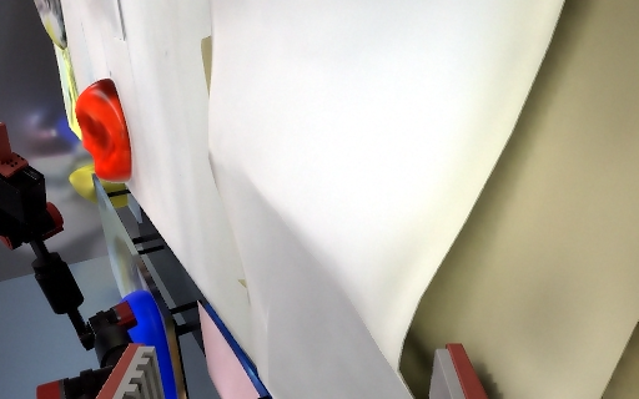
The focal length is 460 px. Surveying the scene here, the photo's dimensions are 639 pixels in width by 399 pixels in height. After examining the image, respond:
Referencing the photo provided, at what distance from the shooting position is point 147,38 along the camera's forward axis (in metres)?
0.66

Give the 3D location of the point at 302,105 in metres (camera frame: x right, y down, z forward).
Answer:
(-0.009, -0.053, 0.258)

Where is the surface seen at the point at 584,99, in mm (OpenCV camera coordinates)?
(66, -25, 116)

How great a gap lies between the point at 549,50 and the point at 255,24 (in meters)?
0.24

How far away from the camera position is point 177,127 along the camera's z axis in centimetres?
61.4

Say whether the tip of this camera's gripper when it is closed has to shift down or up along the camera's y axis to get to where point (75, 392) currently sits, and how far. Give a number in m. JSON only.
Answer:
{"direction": "down", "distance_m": 0.240}

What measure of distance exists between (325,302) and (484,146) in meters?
0.16

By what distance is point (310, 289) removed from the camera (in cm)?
29.2

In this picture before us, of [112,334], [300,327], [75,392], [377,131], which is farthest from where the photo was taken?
[112,334]

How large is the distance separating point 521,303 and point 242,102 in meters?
0.25

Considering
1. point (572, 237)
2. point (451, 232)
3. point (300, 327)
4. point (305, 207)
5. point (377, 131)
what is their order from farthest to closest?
point (300, 327)
point (305, 207)
point (377, 131)
point (451, 232)
point (572, 237)

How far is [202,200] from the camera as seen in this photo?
574 mm

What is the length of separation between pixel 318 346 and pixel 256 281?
153 millimetres

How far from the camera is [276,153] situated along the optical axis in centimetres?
27.1

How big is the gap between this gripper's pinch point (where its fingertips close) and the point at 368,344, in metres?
0.10

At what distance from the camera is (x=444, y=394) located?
0.11 metres

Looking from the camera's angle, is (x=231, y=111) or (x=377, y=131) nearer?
(x=377, y=131)

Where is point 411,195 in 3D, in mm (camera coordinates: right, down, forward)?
(31, -1, 153)

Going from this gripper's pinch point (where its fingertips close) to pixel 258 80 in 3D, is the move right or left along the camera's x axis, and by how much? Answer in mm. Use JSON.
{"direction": "left", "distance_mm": 35}

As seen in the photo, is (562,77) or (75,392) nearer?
(562,77)

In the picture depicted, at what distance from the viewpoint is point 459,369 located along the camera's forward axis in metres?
0.11

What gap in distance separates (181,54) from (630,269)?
1.683 feet

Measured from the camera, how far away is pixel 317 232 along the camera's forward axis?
210mm

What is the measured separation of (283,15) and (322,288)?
0.17 meters

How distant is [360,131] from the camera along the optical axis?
0.20 metres

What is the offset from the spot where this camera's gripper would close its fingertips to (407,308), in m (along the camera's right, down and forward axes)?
(0.030, -0.015, 0.009)

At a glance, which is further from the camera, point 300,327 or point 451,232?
point 300,327
